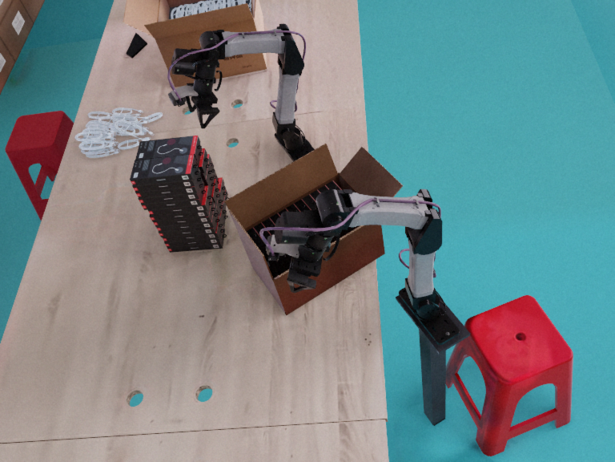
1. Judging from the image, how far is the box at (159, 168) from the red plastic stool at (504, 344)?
1.18 m
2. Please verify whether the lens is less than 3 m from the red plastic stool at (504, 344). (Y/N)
Y
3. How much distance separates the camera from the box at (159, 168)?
1.85 m
